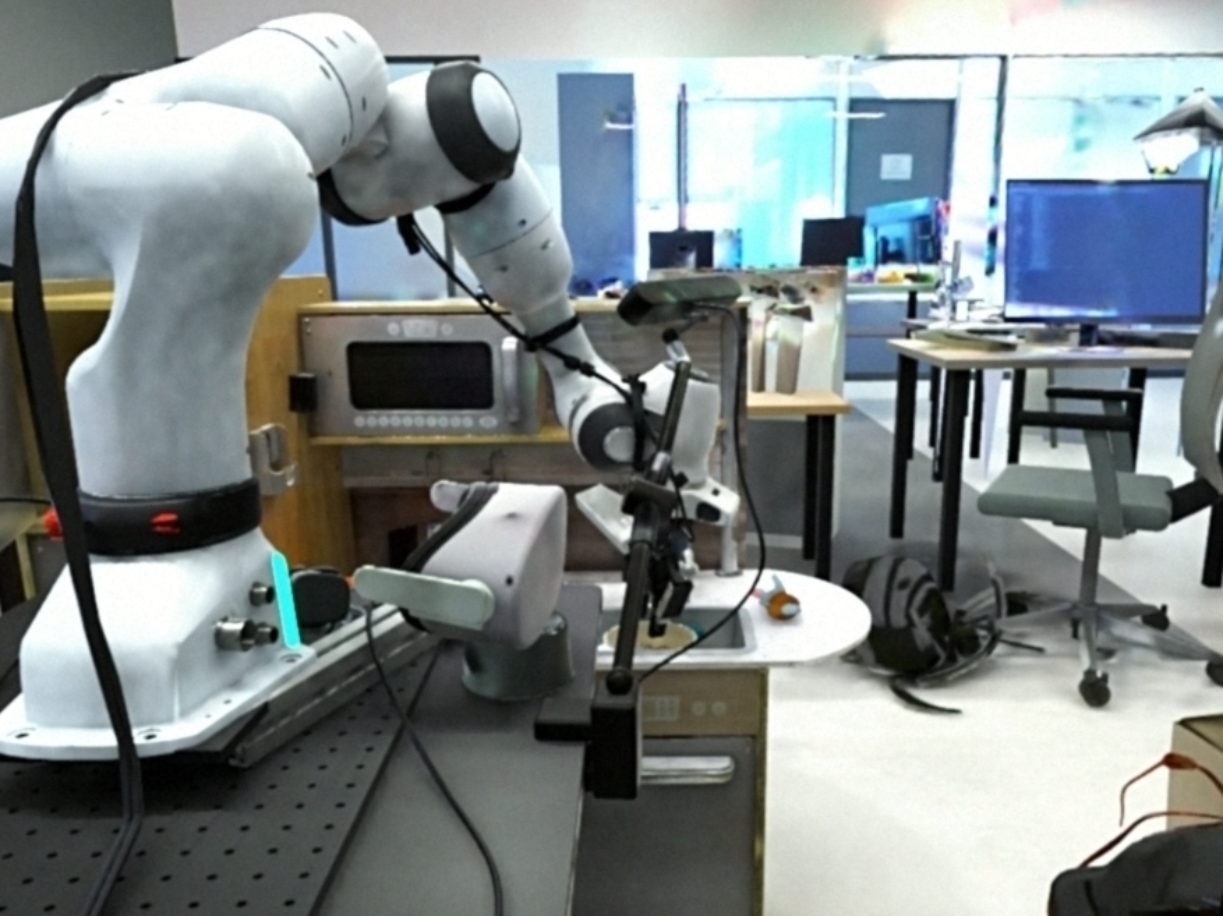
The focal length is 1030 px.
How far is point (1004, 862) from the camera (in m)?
1.842
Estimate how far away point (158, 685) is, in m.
0.643
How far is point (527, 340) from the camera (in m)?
1.205
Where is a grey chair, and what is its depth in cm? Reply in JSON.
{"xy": [1095, 499], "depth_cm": 248.7}
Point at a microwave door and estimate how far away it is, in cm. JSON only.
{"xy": [392, 391], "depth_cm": 141.7}
